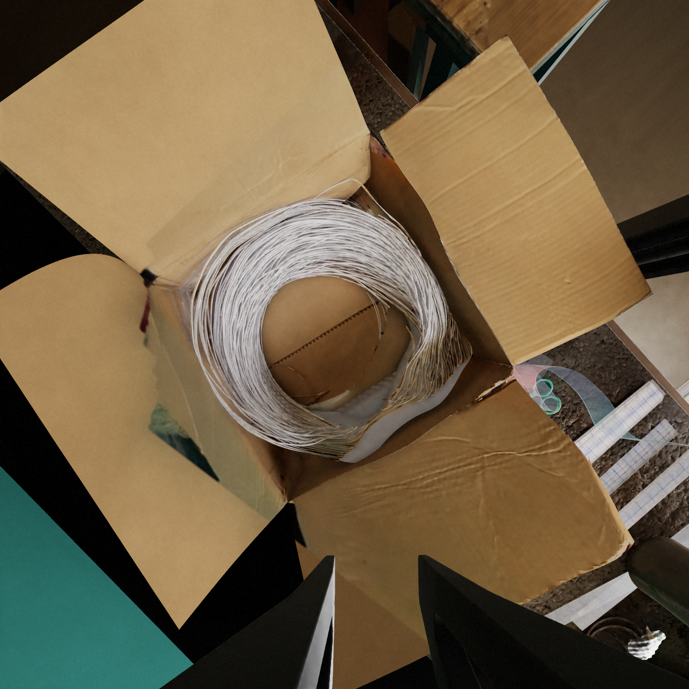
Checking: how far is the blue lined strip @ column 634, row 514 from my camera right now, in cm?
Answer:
The camera is 39.1 centimeters from the blue lined strip @ column 634, row 514.
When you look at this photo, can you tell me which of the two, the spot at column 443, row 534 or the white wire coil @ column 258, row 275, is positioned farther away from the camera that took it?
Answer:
The white wire coil @ column 258, row 275 is further away.
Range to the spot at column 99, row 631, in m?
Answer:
The spot at column 99, row 631 sits about 0.568 meters away.
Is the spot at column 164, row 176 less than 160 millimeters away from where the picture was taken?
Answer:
no
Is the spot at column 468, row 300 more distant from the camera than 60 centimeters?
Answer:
no
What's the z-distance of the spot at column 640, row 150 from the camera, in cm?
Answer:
Roughly 121.8 centimeters from the viewpoint.
